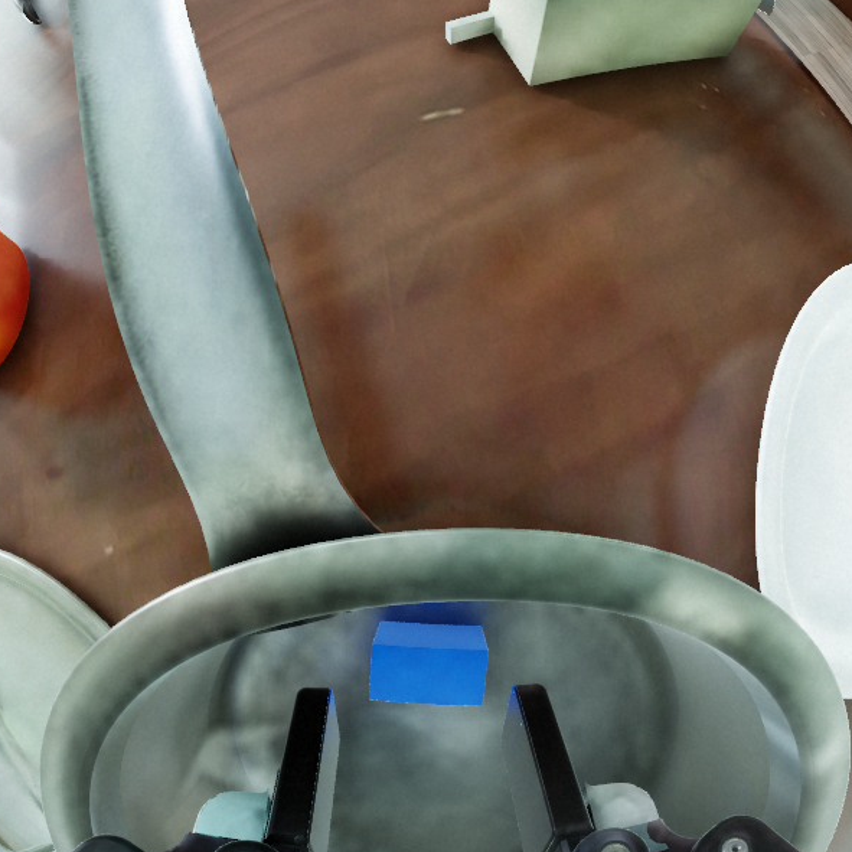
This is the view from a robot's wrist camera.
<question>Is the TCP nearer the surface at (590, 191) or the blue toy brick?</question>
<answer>the blue toy brick</answer>
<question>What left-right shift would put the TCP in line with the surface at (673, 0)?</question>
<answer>right 8.9 cm</answer>
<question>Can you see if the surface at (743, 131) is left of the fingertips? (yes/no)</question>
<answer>no</answer>
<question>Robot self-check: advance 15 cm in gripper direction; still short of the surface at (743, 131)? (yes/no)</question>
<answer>no</answer>
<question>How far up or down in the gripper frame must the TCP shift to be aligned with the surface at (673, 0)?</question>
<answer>up 18.6 cm</answer>
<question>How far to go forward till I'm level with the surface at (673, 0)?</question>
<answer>7.0 cm</answer>
